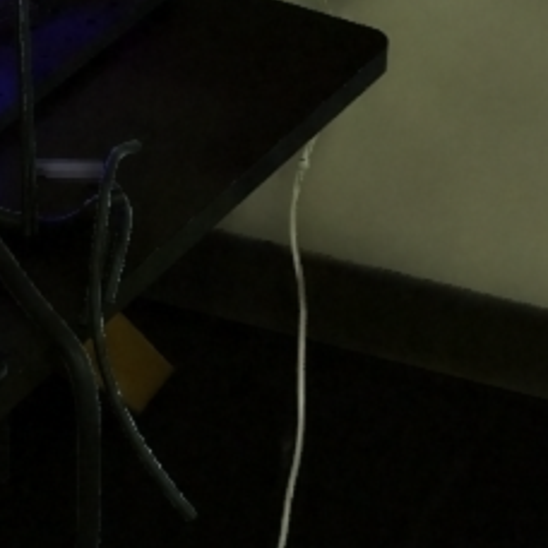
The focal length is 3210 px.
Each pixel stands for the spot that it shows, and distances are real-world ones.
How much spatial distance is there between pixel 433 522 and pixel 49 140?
3.705 ft

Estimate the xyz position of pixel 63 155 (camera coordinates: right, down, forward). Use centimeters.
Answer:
(-11.9, -6.7, 181.8)

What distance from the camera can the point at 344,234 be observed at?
9.991 ft

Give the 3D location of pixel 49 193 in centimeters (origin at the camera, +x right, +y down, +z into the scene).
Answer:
(-12.5, -4.5, 178.4)

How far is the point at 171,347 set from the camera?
10.196 ft

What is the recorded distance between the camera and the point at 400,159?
2.977 m

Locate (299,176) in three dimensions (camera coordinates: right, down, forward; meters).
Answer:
(0.023, -0.088, 2.927)

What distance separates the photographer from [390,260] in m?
3.040

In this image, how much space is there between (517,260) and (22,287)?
1343 millimetres

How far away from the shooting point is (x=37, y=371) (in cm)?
165.9

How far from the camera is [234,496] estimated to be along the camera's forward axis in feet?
9.552

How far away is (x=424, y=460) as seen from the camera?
2.964m

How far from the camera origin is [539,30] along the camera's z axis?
2848mm

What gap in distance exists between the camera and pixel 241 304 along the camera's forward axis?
123.35 inches
